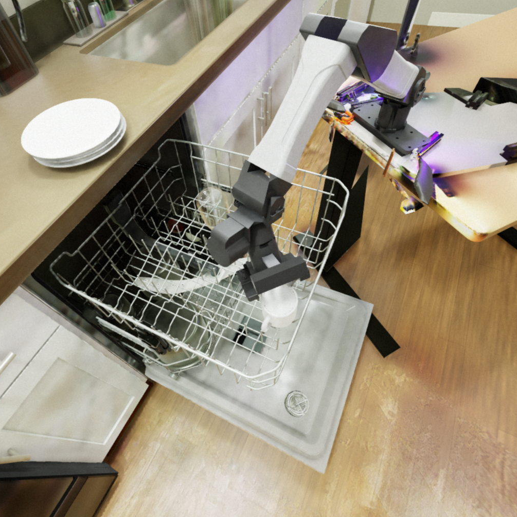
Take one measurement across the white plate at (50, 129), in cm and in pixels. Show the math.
Physical size: about 20.2 cm
Edge pixels: (22, 146), (118, 110)
Size in the image = sqrt((118 - 22)^2 + (146 - 110)^2) = 103 px
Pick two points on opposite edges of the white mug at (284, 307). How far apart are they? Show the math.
Physical size: about 7.3 cm
Edge pixels: (261, 308), (297, 307)
Size in the image = sqrt((297 - 261)^2 + (308 - 307)^2) = 36 px
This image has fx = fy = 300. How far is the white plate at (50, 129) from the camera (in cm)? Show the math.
Distance = focal length * physical size / size in the image = 300 * 20.2 / 103 = 58.8 cm
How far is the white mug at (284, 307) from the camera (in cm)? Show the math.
Distance = focal length * physical size / size in the image = 300 * 7.3 / 36 = 60.8 cm
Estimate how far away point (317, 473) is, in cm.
105.1
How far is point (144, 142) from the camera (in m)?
0.674
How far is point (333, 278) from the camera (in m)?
1.415
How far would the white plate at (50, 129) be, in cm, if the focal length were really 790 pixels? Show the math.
Distance = focal length * physical size / size in the image = 790 * 20.2 / 103 = 154.9 cm
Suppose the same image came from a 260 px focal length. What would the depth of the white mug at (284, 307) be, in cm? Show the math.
Distance = focal length * physical size / size in the image = 260 * 7.3 / 36 = 52.7 cm
